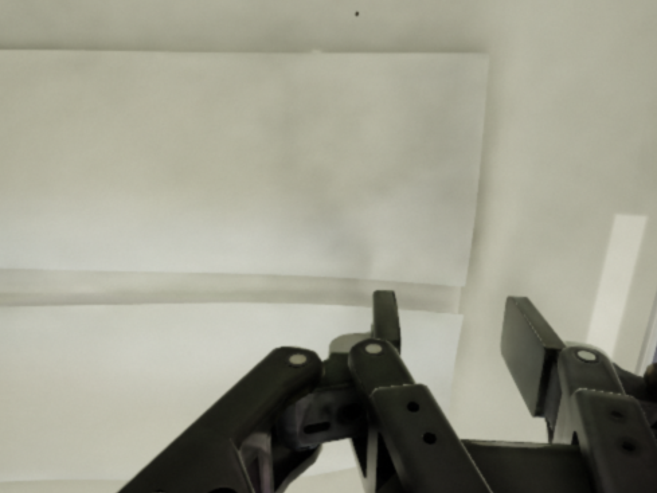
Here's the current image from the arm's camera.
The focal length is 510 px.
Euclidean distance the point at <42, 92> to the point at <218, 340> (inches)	4
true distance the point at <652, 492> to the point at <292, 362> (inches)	3
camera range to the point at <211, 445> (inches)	4
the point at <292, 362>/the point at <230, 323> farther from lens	point at <230, 323>
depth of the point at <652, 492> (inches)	3
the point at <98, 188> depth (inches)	7
